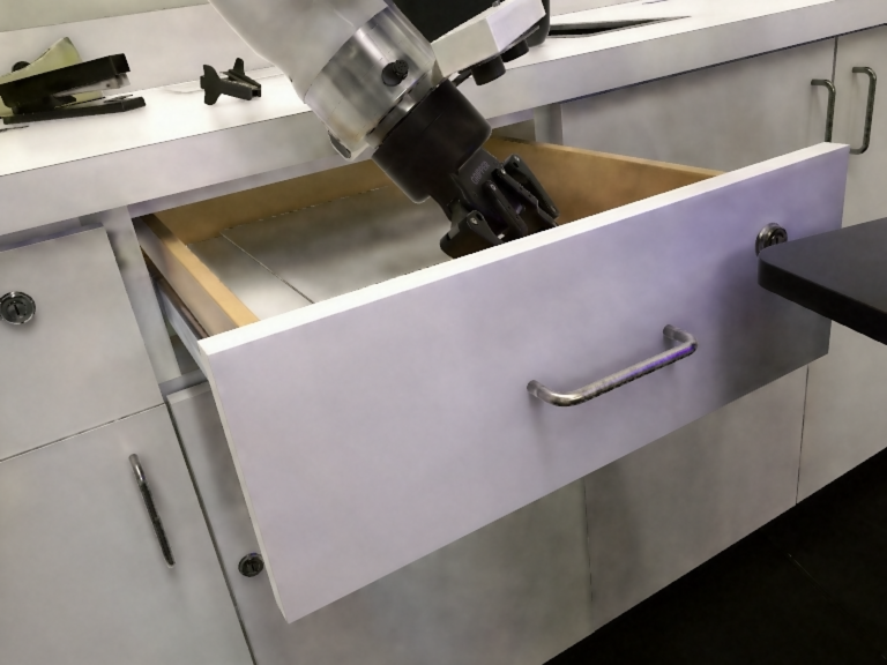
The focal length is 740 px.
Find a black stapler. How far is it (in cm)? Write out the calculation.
Position in the image: (39, 92)
Opposite edges: (63, 68), (75, 117)
Size in pixels = √((75 - 63)² + (117 - 68)²) = 50 px
Physical size ≈ 5.1 cm
Depth = focal length · physical size / size in pixels = 740 · 5.1 / 50 = 75.5 cm
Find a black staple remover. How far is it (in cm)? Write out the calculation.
Position in the image: (236, 83)
Opposite edges: (200, 84), (250, 78)
Size in pixels = √((250 - 200)² + (84 - 78)²) = 50 px
Physical size ≈ 4.8 cm
Depth = focal length · physical size / size in pixels = 740 · 4.8 / 50 = 71.0 cm
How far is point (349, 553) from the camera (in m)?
0.376
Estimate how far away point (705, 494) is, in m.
1.053
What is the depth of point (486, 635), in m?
0.911
